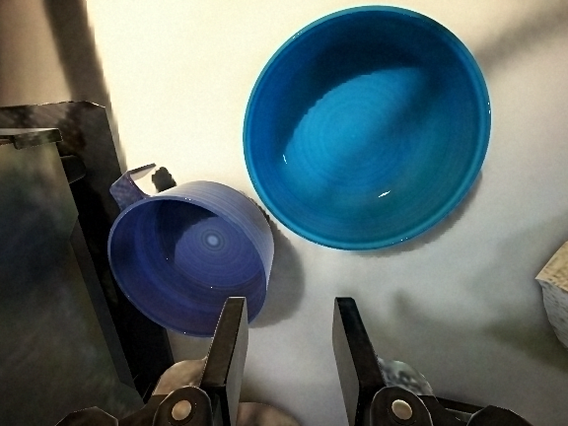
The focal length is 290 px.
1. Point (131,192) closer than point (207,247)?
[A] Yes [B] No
A
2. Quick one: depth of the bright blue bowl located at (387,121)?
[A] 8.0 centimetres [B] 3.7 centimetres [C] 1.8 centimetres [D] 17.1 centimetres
D
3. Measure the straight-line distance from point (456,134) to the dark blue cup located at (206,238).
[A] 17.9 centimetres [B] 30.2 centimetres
A
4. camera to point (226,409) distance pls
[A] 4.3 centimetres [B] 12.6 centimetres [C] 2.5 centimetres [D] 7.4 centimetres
D
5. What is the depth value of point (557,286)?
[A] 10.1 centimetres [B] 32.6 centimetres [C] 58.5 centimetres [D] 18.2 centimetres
D
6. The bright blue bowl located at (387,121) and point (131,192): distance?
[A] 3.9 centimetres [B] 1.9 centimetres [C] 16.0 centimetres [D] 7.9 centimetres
C
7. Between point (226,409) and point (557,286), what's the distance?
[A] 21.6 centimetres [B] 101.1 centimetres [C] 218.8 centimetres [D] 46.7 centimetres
A
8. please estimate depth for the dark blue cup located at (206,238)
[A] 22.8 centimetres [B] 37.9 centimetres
A
